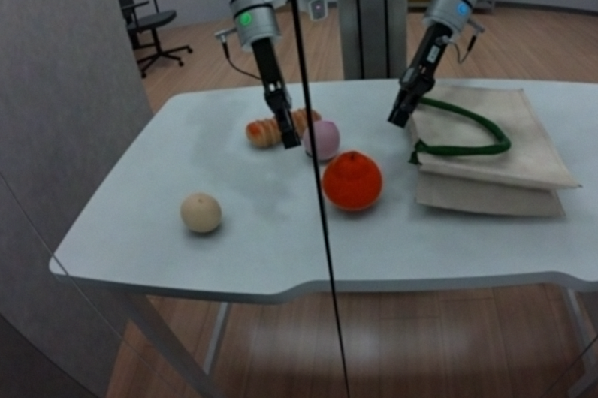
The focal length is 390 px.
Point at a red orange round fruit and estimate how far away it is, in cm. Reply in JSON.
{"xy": [356, 176], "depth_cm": 51.3}
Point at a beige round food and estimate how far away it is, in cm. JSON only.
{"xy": [209, 209], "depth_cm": 52.3}
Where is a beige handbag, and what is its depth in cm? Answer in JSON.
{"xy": [482, 128], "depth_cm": 60.7}
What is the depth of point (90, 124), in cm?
115.0
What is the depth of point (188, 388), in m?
1.05
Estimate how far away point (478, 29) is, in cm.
49.2
